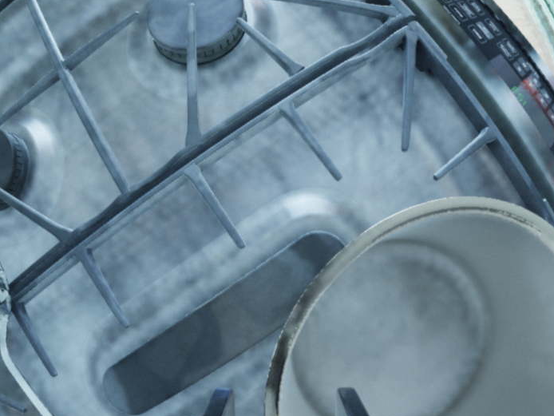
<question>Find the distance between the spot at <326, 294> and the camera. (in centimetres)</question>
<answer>The spot at <326, 294> sits about 23.8 centimetres away.</answer>
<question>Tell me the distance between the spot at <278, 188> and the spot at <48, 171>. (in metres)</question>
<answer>Just about 0.221 metres.</answer>
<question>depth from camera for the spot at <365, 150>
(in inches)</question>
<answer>It's roughly 13.0 inches from the lens.</answer>
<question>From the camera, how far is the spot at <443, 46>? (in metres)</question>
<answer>0.282 metres.</answer>
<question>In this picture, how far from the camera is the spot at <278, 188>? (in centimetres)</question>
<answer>Estimated at 32.7 centimetres.</answer>
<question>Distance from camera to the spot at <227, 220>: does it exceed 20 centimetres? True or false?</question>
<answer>true</answer>
